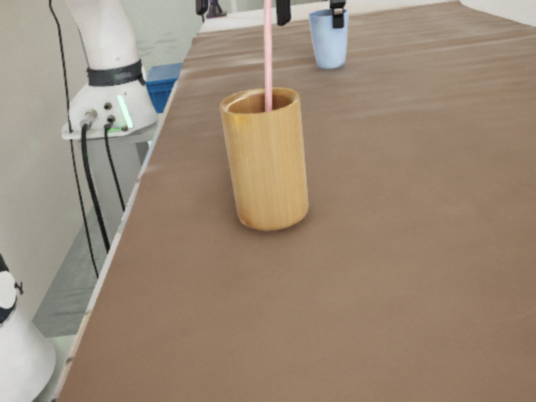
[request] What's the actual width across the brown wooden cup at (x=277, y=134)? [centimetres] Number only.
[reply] 7.7
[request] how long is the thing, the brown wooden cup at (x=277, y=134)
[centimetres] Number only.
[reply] 15.0
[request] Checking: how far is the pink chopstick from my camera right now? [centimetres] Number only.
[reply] 55.6
